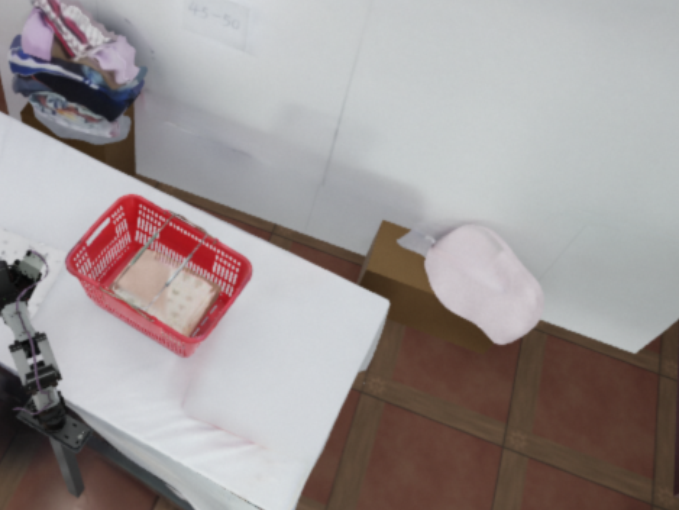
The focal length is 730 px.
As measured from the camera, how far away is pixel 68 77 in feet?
8.34

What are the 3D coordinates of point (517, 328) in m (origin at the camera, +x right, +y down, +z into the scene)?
(0.665, 0.278, 2.899)

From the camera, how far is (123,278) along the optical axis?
7.275ft

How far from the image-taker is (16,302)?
1.76 m

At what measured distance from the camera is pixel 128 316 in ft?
6.93

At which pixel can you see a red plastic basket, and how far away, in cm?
(104,236), 217.1 cm

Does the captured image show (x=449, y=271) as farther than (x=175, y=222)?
Yes

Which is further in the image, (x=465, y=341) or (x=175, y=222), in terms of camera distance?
(x=465, y=341)

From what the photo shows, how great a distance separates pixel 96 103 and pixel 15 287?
976 millimetres

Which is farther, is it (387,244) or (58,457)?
(387,244)

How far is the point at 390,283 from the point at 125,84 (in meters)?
1.32

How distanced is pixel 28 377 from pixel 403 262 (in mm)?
1781

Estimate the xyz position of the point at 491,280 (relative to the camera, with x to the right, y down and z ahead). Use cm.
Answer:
(57.7, 9.8, 293.3)

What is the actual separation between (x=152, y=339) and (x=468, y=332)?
4.872 feet

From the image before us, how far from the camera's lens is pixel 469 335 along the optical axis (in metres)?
3.19

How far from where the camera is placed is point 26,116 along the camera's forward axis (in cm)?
282.4

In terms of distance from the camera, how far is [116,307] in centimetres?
210.6

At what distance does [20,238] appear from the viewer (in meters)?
2.25
